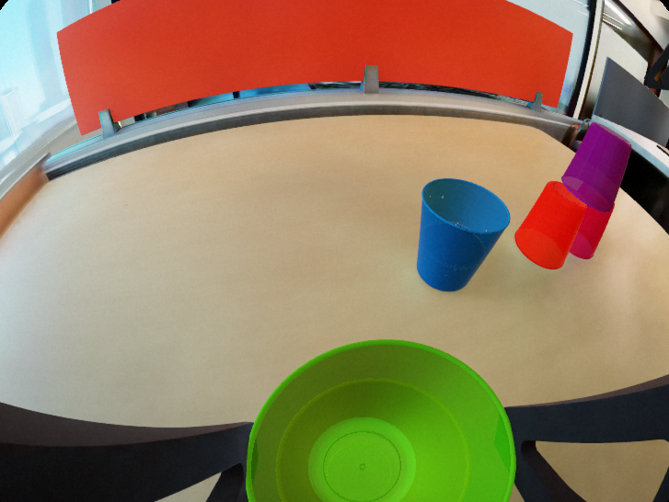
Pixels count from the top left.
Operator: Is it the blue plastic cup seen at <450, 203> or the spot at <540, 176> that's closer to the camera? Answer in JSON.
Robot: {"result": "blue plastic cup seen at <450, 203>"}
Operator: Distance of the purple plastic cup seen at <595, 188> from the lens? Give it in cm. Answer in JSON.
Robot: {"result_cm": 21}
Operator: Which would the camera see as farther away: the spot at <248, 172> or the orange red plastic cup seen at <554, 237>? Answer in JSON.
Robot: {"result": "spot at <248, 172>"}
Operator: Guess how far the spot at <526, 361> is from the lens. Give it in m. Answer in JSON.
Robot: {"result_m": 0.19}
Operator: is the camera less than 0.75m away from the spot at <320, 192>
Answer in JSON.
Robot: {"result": true}
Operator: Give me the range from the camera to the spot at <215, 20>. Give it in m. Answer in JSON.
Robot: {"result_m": 0.44}
